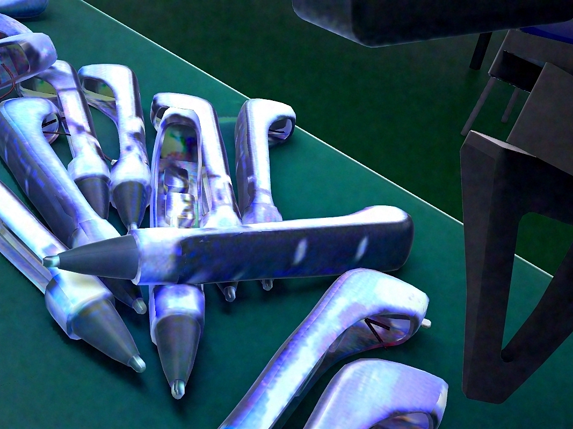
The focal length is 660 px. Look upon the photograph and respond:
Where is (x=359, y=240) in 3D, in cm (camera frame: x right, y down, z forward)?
(3.3, 1.2, 29.7)

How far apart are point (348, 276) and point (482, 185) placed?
0.101 m

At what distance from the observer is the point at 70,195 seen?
0.958ft

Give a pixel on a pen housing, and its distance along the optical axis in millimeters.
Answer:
[298,241], 280 millimeters

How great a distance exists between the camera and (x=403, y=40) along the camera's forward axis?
0.105 metres

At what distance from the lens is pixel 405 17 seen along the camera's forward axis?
102 millimetres

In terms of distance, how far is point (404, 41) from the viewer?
0.345 ft

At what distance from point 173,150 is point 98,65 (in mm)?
107

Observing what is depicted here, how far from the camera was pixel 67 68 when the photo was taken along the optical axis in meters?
0.407

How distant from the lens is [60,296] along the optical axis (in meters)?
0.244

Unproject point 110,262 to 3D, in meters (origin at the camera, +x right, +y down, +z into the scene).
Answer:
(-0.065, 0.018, 0.243)

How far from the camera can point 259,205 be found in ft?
1.042

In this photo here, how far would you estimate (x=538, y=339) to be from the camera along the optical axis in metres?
0.196

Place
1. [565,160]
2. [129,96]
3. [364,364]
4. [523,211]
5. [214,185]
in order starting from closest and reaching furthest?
[565,160] < [523,211] < [364,364] < [214,185] < [129,96]

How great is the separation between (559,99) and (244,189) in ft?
0.647

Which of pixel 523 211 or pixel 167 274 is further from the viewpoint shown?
pixel 167 274

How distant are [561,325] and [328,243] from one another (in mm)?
113

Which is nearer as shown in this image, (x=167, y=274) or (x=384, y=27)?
(x=384, y=27)
